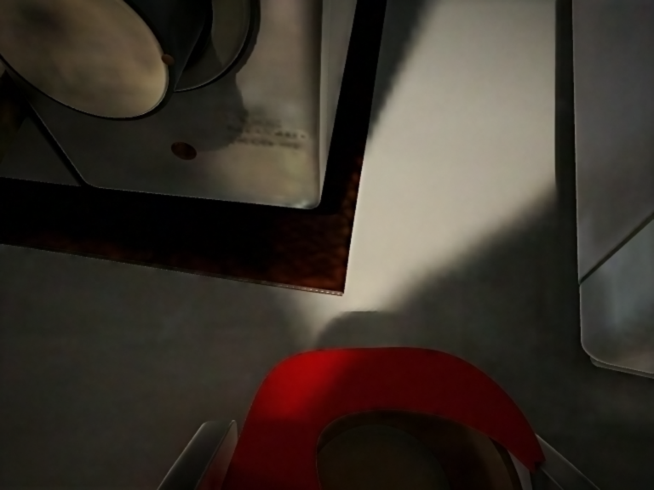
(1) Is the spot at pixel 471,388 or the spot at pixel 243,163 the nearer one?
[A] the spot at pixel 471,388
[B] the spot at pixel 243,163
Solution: A
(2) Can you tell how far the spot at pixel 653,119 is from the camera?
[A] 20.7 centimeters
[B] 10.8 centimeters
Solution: B
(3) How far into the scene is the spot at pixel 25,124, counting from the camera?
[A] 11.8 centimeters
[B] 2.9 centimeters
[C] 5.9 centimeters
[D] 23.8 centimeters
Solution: A
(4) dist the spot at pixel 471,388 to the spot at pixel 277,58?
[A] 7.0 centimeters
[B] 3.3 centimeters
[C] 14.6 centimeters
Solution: A
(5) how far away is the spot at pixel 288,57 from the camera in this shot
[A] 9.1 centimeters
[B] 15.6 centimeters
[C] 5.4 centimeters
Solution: A
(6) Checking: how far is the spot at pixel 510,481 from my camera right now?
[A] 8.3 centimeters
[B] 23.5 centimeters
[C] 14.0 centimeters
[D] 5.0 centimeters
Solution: A
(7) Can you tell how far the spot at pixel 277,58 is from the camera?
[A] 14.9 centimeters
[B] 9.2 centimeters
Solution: B
